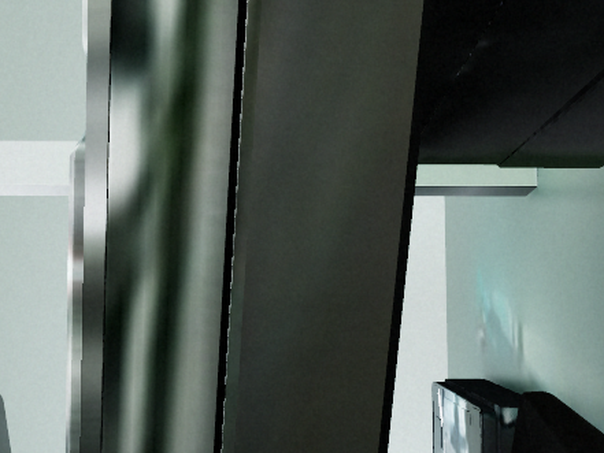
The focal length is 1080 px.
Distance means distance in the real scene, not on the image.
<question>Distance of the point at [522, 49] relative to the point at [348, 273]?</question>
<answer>4.4 in.</answer>
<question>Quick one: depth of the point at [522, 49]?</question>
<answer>7.4 in.</answer>
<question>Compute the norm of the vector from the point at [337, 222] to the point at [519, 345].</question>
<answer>36.3 in.</answer>
